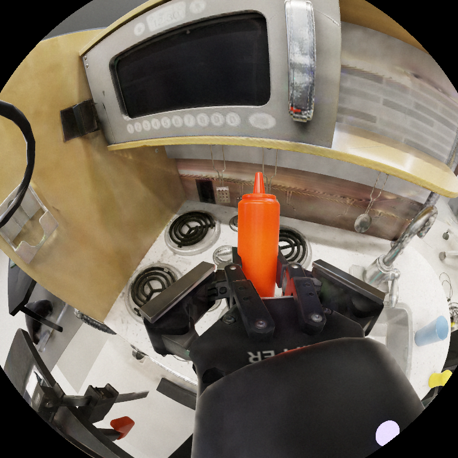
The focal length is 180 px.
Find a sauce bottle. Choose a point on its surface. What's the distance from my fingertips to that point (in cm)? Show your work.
Where the fingertips would meet: at (254, 254), depth ≈ 16.9 cm
Sauce bottle: at (266, 209), depth ≈ 13.3 cm
Forward = object depth − fingertip depth = 13.3 − 16.9 = -3.6 cm
Right of the fingertips ≈ 0.4 cm
Down from the fingertips ≈ -3.9 cm
Straight-line distance = √(forward² + right² + down²) = √((-3.6)² + 0.4² + (-3.9)²) = 5.3 cm
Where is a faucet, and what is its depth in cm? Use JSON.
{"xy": [419, 221], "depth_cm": 15.5}
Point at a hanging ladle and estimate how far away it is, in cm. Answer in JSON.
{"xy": [364, 218], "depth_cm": 28.2}
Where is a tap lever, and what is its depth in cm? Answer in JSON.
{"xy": [395, 294], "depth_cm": 22.1}
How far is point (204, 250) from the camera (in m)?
0.377
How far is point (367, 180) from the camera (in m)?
0.257
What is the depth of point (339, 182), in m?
0.309
